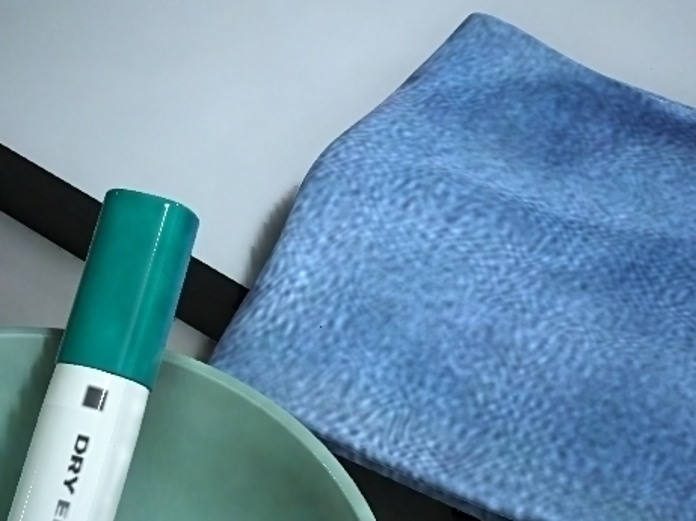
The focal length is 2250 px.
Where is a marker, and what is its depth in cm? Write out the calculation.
Location: (89, 461)
Opposite edges: (31, 438), (129, 468)
Size in pixels = √((129 − 31)² + (468 − 438)²) = 102 px
Actual size ≈ 1.9 cm
Depth = focal length × actual size ÷ size in pixels = 2250 × 1.9 ÷ 102 = 41.9 cm
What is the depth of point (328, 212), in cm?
50.6
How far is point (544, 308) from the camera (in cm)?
48.8
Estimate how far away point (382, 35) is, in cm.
59.8
